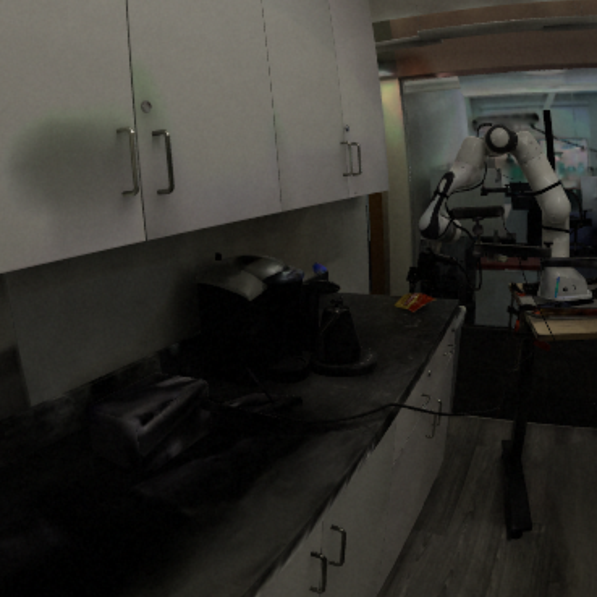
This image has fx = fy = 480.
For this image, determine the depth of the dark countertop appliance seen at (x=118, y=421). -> 0.83 m
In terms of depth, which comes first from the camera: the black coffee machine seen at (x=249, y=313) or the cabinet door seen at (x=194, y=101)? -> The cabinet door
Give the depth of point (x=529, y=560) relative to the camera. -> 1.51 m
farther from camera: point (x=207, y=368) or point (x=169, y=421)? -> Point (x=207, y=368)
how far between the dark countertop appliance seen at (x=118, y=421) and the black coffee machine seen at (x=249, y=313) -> 0.47 m
